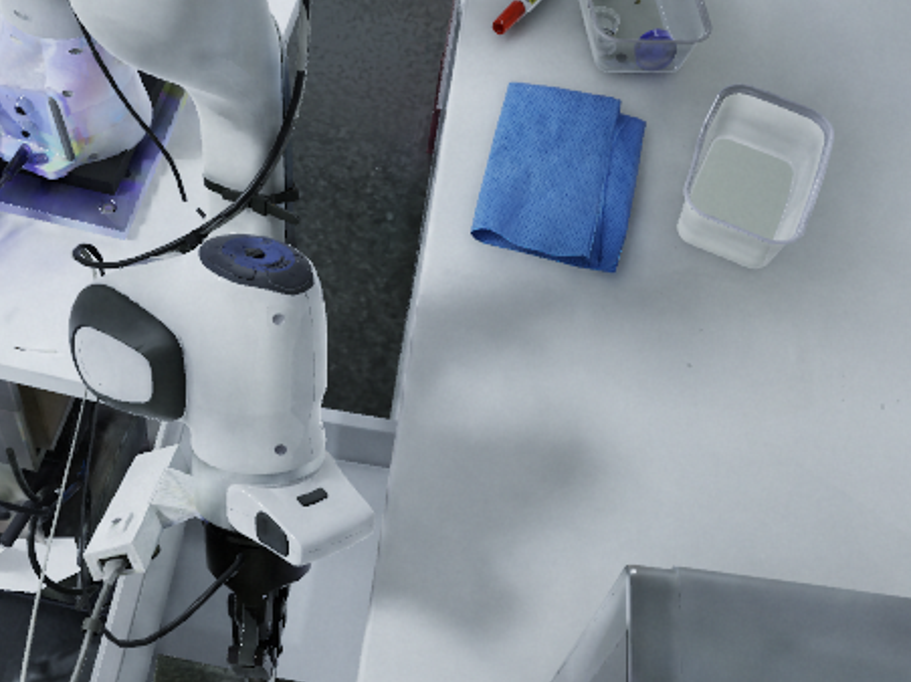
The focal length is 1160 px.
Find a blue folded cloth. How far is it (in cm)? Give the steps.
Pixel: (564, 156)
Edge pixels: (488, 155), (633, 192)
Span in the image = sqrt((633 - 488)^2 + (192 - 155)^2) = 150 px
Physical span ≈ 13.5 cm
Depth = focal length * physical span / span in the image = 1160 * 13.5 / 150 = 104.4 cm
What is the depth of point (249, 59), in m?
0.674
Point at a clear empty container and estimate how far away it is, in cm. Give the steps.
Pixel: (760, 152)
Edge pixels: (693, 157), (815, 198)
Span in the image = sqrt((815 - 693)^2 + (198 - 157)^2) = 129 px
Physical span ≈ 11.2 cm
Depth = focal length * physical span / span in the image = 1160 * 11.2 / 129 = 100.7 cm
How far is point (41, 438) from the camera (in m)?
1.339
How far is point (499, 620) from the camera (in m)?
0.845
